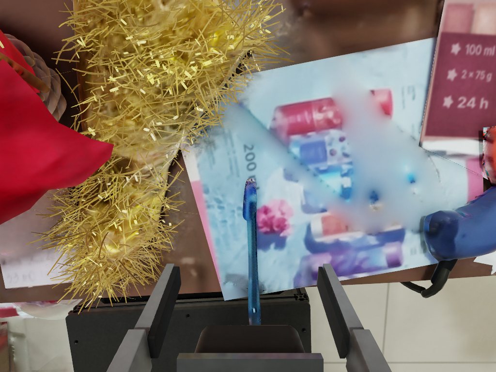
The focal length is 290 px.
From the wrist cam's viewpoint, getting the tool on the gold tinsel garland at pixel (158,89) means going up.
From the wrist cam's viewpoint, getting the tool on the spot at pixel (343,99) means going up.
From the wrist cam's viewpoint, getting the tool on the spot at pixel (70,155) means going up.
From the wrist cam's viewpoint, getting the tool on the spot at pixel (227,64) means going up.
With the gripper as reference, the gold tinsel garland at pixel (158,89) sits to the left.
